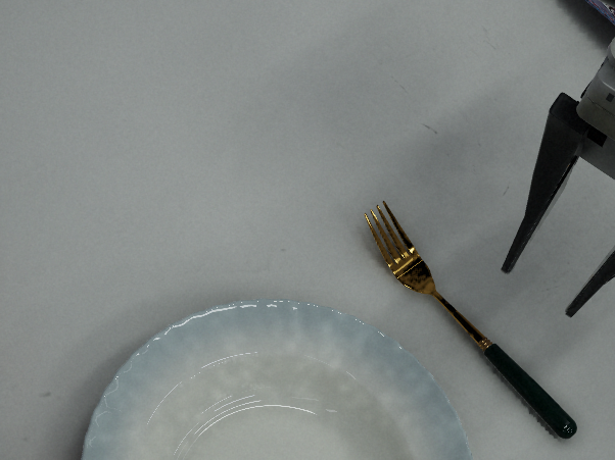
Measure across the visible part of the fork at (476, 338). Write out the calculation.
Actual size: about 17.8 cm
Edge pixels: (375, 221), (562, 438)
Size in the image = sqrt((562 - 375)^2 + (438 - 221)^2) = 286 px
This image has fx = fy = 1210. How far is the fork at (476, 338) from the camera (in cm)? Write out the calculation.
Distance from the camera = focal length * actual size / size in the image = 1210 * 17.8 / 286 = 75.3 cm
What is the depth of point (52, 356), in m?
0.69
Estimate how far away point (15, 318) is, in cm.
69.5
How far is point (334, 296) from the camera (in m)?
0.76
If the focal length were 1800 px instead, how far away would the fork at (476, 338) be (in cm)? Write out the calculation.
Distance from the camera = focal length * actual size / size in the image = 1800 * 17.8 / 286 = 112.0 cm
